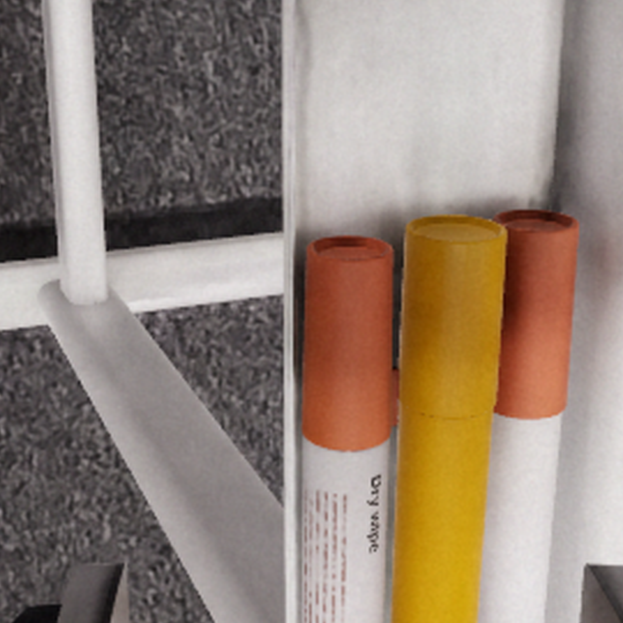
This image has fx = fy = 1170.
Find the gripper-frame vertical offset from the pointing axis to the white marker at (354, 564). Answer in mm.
39 mm down
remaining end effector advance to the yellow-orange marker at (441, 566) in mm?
73 mm
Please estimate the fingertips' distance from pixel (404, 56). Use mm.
112 mm
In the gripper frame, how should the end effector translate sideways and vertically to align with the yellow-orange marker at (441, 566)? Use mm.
24 mm right, then 43 mm down
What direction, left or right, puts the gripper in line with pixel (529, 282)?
right
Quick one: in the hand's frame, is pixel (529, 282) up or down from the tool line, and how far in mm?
19 mm up
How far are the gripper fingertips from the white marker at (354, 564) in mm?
78 mm
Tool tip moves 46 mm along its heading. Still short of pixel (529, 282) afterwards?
yes
